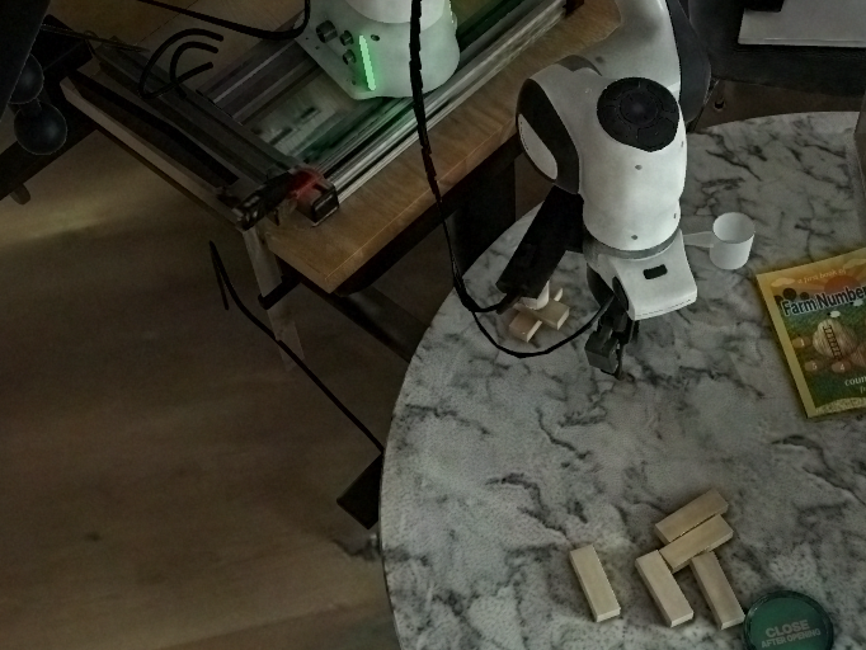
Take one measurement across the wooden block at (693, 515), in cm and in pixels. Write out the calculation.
Real size ≈ 7.7 cm
Opposite edges: (659, 537), (722, 497)
Size in the image = √((722 - 659)² + (537 - 497)²) = 75 px
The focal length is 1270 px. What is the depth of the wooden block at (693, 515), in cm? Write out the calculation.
Distance from the camera = focal length × real size / size in the image = 1270 × 7.7 / 75 = 130.4 cm
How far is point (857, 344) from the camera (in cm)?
137.8
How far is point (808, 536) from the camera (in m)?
1.282
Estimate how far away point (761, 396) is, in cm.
136.5
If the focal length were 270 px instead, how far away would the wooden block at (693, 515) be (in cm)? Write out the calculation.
Distance from the camera = focal length × real size / size in the image = 270 × 7.7 / 75 = 27.7 cm
